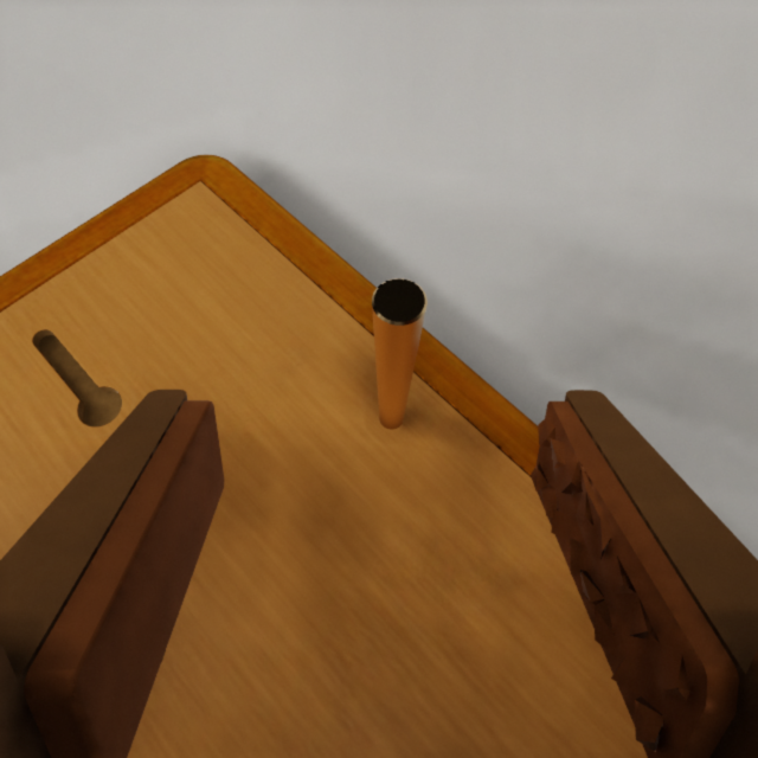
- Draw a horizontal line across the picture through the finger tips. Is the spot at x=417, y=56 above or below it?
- Above.
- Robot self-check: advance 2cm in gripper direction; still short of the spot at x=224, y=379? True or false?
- True.
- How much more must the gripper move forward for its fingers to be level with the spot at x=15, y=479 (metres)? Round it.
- About 0.03m.
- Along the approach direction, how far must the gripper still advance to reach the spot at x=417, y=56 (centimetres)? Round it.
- About 10cm.
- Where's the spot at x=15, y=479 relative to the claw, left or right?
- Left.
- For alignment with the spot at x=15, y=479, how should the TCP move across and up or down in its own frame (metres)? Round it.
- 0.07m left, 0.03m down.
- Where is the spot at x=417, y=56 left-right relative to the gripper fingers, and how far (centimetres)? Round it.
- 1cm right.
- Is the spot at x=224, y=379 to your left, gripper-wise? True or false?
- True.
